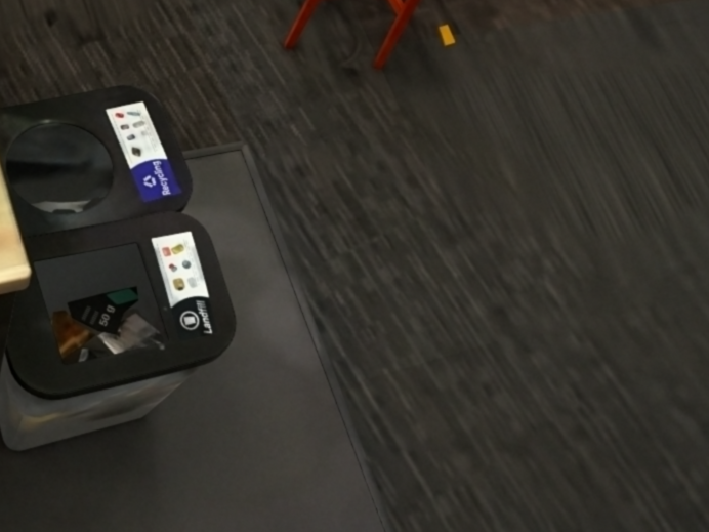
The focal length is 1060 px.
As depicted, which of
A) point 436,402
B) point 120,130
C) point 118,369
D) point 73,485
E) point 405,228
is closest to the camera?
point 118,369

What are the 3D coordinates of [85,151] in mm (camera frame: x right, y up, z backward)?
(-550, 235, -2139)

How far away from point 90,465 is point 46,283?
18.10 inches

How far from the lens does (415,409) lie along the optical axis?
8.359 feet

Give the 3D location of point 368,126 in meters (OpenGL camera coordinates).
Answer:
(0.037, 0.374, -2.852)

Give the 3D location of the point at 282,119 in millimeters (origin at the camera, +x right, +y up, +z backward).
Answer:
(-189, 383, -2765)

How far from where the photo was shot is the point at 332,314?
257.5 centimetres

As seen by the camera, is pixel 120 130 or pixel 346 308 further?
pixel 346 308

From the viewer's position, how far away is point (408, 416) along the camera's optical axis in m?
2.533

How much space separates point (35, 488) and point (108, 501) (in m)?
0.152

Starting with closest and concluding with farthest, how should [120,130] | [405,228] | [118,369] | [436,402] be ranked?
[118,369], [120,130], [436,402], [405,228]

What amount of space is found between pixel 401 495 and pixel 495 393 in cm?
37.5

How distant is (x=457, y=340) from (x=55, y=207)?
104.4 centimetres

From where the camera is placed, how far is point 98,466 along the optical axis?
2231 mm

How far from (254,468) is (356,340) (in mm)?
411

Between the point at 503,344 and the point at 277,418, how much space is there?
63.9 centimetres

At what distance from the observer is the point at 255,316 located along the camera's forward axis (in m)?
2.504

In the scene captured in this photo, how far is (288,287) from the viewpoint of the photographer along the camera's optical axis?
2566 mm

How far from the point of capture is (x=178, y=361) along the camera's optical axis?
5.971 ft

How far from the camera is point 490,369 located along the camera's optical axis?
2.666m

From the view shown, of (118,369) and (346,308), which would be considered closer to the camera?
(118,369)

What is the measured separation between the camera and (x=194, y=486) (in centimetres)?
228.6

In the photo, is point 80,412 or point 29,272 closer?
point 29,272
